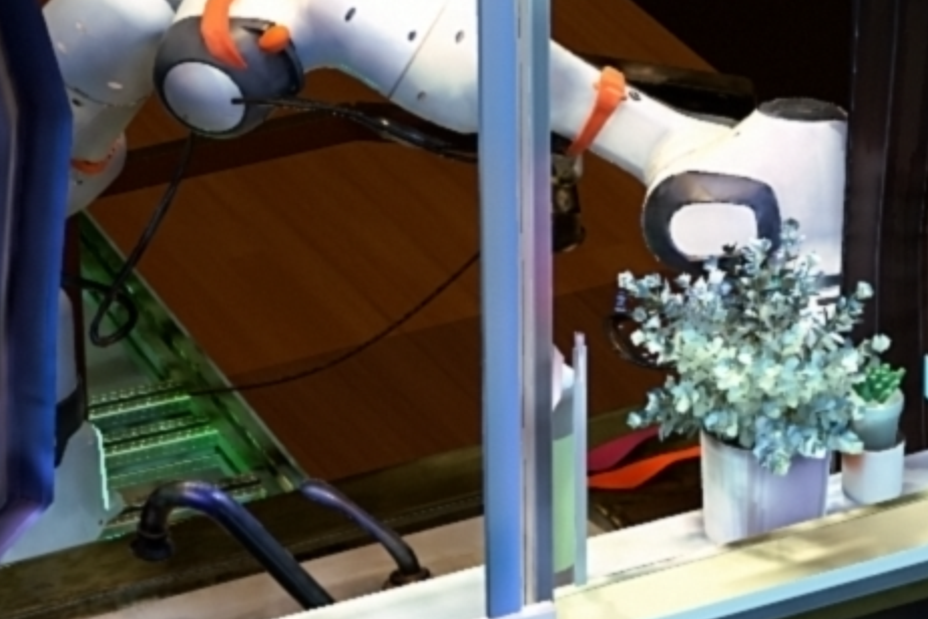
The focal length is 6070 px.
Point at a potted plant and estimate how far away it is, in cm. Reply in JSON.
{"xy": [788, 410], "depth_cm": 451.6}
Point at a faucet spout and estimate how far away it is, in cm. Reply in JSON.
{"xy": [197, 497], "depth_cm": 464.2}
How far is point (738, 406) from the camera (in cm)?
449.8
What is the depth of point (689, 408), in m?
4.52
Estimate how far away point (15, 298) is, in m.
4.28
